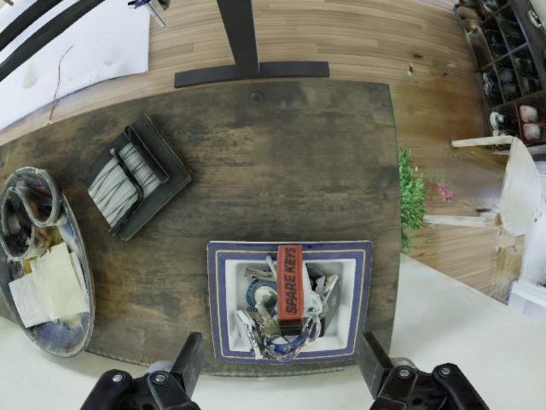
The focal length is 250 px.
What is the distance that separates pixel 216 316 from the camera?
0.764 feet

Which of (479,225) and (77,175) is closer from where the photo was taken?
(77,175)

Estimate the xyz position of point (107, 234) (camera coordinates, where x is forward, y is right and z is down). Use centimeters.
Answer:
(25.6, -20.3, 3.6)

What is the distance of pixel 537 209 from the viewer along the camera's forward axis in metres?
0.53

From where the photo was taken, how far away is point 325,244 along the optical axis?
0.23 meters

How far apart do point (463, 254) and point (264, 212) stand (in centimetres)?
130.4

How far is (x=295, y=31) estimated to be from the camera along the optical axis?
968 millimetres

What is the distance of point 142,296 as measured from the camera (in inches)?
10.21

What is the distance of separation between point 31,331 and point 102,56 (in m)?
1.38

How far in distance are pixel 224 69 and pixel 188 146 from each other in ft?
2.74

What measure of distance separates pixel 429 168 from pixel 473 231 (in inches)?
18.28

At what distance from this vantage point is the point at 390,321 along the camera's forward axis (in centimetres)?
26.1

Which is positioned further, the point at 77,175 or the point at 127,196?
the point at 77,175

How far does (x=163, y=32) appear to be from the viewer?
96.6 centimetres

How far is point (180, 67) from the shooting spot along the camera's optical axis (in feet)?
3.21

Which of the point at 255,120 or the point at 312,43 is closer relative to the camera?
the point at 255,120

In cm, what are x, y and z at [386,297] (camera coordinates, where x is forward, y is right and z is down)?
(25.9, 13.5, 11.0)
